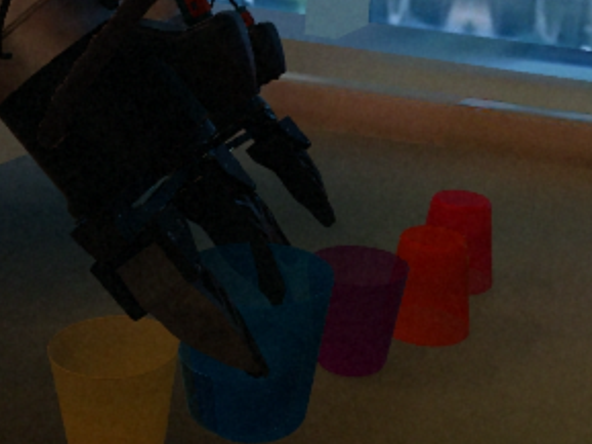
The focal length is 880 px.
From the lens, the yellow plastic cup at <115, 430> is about 20.4 in away.
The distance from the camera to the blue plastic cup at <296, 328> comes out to 16.3 in.
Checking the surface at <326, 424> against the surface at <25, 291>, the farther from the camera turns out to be the surface at <25, 291>.
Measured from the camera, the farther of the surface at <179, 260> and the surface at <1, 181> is the surface at <1, 181>.
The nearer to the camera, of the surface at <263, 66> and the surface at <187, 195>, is the surface at <187, 195>.
